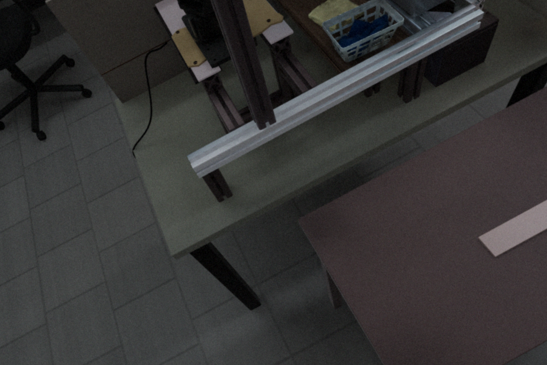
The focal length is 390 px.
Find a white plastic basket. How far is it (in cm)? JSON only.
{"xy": [380, 1], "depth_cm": 86.9}
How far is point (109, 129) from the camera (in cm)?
220.4
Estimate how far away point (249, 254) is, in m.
1.658
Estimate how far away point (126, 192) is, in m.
1.964
